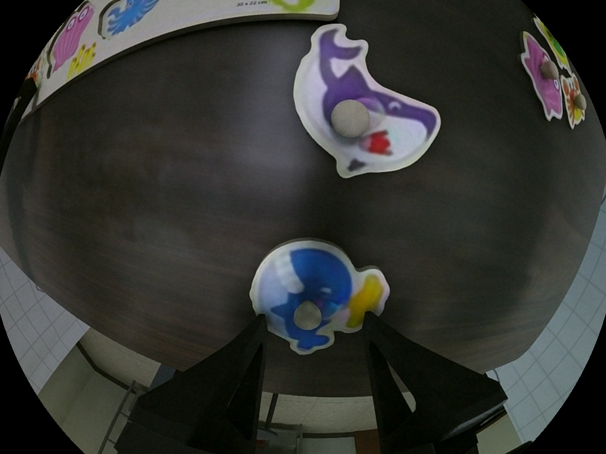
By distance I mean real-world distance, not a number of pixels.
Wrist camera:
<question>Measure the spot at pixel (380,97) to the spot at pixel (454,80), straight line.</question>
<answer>Close to 43 millimetres.</answer>
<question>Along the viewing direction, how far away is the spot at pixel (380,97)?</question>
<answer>Estimated at 68 millimetres.</answer>
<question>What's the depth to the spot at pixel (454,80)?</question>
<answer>The spot at pixel (454,80) sits about 65 millimetres away.</answer>
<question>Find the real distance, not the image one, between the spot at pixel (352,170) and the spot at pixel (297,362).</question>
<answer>They're about 124 millimetres apart.</answer>
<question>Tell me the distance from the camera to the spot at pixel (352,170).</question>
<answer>Estimated at 79 millimetres.</answer>
